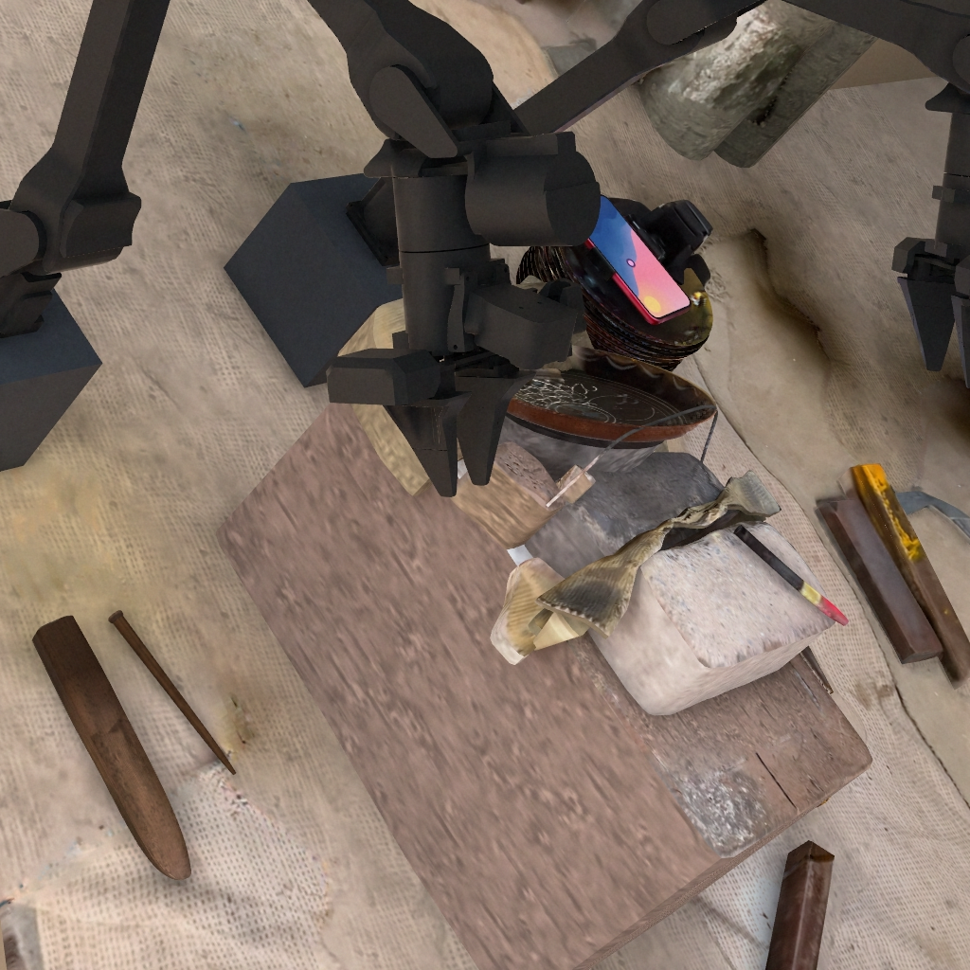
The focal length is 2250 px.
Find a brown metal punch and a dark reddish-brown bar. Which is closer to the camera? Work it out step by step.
Brown metal punch: pixel (166, 685), depth ≈ 175.1 cm
Dark reddish-brown bar: pixel (809, 888), depth ≈ 203.7 cm
Depths: 175.1 < 203.7
Closer: brown metal punch
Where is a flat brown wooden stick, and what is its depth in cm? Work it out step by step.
Pixel: (120, 744)
Edge pixels: (50, 622), (181, 879)
Span in the image = √((181 − 50)² + (879 − 622)²) = 288 px
Physical span ≈ 21.6 cm
Depth = focal length × physical span ÷ span in the image = 2250 × 21.6 ÷ 288 = 168.8 cm
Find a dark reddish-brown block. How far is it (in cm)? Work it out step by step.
Pixel: (837, 514)
Edge pixels: (833, 501), (925, 660)
Span in the image = √((925 − 833)² + (660 − 501)²) = 184 px
Physical span ≈ 20.3 cm
Depth = focal length × physical span ÷ span in the image = 2250 × 20.3 ÷ 184 = 248.2 cm
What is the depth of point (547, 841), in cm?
170.2
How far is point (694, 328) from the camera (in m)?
2.31
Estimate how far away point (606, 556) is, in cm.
165.0
